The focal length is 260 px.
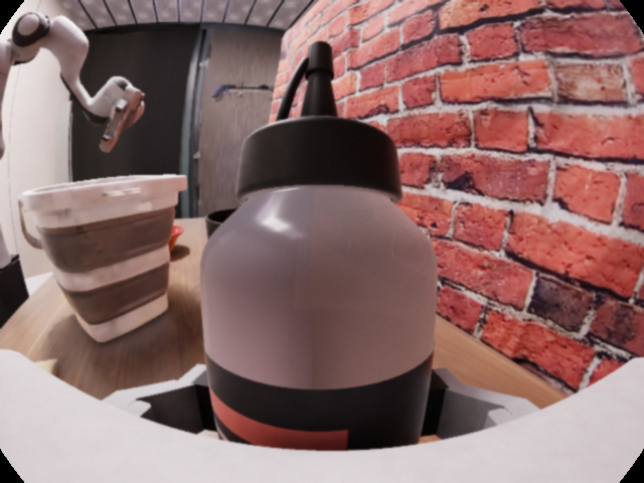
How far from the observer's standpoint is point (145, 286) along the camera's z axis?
0.964ft

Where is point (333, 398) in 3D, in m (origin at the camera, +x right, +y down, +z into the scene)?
(0.002, 0.027, 0.040)

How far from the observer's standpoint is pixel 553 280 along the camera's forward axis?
0.742 ft

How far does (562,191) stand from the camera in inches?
8.64

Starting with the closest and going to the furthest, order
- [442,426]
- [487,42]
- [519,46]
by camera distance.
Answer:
[442,426] → [519,46] → [487,42]

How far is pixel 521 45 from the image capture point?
8.38 inches

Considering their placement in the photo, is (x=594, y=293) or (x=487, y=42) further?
(x=487, y=42)

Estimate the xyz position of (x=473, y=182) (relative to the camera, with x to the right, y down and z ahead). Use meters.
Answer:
(0.226, -0.088, 0.344)

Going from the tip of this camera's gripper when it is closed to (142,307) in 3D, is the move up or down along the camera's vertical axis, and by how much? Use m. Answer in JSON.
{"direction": "down", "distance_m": 0.040}

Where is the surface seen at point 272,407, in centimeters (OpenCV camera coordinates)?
(-0.9, 3.0, 4.1)

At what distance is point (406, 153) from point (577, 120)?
31.0 centimetres

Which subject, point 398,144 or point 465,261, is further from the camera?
point 398,144

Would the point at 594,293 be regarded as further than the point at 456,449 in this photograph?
Yes

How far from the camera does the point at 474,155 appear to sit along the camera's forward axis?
0.336 m

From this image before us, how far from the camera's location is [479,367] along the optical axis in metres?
0.267

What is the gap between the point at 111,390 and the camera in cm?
18.2

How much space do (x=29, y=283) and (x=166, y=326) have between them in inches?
52.47

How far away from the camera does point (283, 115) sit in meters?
0.067

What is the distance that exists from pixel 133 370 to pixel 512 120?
0.568m

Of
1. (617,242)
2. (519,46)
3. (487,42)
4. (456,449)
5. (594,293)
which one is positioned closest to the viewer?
(456,449)

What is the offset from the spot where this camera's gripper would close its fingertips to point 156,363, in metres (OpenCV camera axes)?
(-0.191, 0.090, 0.160)

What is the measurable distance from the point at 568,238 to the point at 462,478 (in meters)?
0.331

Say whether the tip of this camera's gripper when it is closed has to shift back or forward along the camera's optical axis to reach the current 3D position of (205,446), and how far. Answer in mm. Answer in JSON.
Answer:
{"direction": "back", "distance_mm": 52}

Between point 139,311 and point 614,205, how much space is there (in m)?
0.595

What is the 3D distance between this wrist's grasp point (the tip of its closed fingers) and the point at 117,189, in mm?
267

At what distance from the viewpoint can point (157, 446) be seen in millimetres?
26

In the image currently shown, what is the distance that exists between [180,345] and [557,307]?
469 mm
